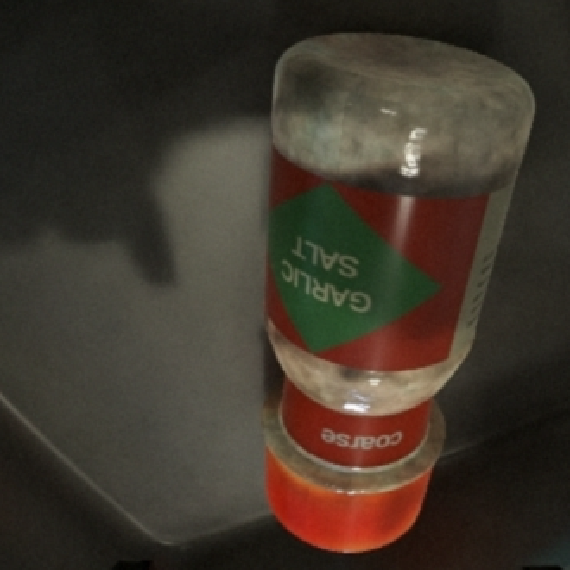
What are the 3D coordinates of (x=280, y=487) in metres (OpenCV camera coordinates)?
(-0.002, 0.048, 0.152)

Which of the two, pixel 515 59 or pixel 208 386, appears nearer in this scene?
pixel 515 59

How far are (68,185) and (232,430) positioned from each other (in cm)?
8.6

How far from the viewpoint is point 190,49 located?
12.7cm

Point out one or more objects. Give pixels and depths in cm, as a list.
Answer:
- red capped spice bottle [436, 168]: 9.5 cm

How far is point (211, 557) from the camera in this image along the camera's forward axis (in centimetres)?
21.2

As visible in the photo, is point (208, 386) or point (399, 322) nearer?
point (399, 322)

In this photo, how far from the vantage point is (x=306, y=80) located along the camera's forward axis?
0.097 m

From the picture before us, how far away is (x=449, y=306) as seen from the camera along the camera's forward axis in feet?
0.368

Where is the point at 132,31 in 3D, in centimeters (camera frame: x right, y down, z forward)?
(-3.1, -5.1, 12.4)

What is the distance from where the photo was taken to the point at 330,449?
138 mm

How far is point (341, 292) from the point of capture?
0.110 m

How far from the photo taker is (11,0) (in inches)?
4.61

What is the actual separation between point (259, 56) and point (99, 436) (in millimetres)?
117

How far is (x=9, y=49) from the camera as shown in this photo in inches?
4.84

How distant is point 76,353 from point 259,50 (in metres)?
0.090

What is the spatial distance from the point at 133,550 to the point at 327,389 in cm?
12.3
